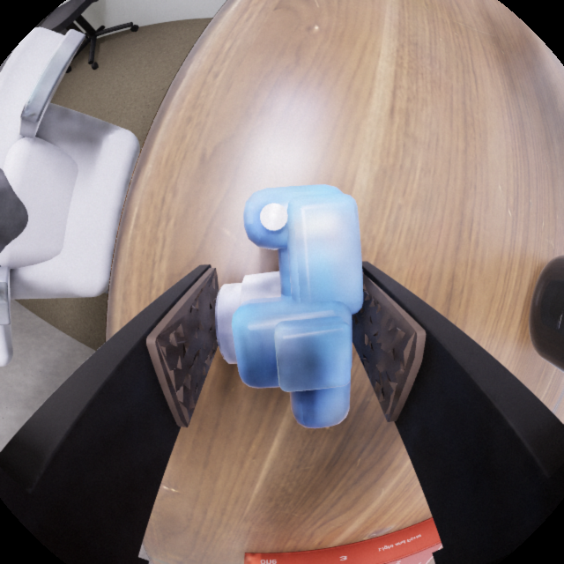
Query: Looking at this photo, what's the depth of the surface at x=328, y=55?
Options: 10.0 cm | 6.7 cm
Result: 10.0 cm
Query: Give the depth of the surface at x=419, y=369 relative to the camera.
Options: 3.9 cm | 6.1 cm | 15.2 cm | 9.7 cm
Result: 3.9 cm
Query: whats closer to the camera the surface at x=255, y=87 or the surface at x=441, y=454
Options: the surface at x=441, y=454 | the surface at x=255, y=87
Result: the surface at x=441, y=454
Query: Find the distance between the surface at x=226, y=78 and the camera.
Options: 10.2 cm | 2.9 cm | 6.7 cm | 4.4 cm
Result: 10.2 cm
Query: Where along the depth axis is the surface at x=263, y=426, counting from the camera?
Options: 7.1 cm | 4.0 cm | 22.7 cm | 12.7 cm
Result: 12.7 cm
